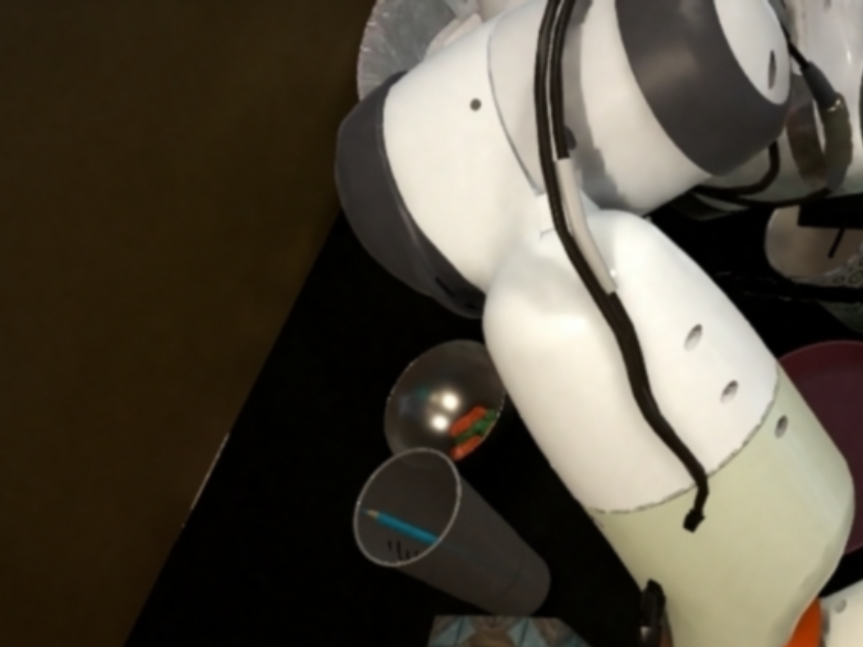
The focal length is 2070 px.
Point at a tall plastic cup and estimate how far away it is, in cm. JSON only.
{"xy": [458, 565], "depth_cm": 158.7}
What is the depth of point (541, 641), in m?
1.51
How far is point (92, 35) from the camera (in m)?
1.78
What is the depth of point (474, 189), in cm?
91.1
